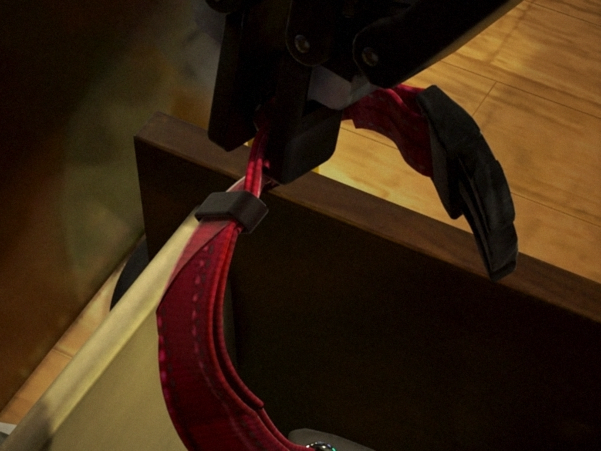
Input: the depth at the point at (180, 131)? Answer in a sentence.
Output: The camera is separated from the point at (180, 131) by 64.4 cm.
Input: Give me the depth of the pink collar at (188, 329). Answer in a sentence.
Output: The pink collar at (188, 329) appears at a camera distance of 44.0 cm.
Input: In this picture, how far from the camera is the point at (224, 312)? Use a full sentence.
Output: The camera's distance to the point at (224, 312) comes out to 67.8 cm.
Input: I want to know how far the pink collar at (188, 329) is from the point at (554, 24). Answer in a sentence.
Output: Between the pink collar at (188, 329) and the point at (554, 24), the distance is 171.9 cm.
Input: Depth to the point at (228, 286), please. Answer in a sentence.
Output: The camera sees the point at (228, 286) at a depth of 67.2 cm.
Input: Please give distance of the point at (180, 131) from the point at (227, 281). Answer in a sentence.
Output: The segment joining the point at (180, 131) and the point at (227, 281) has a length of 6.1 cm.
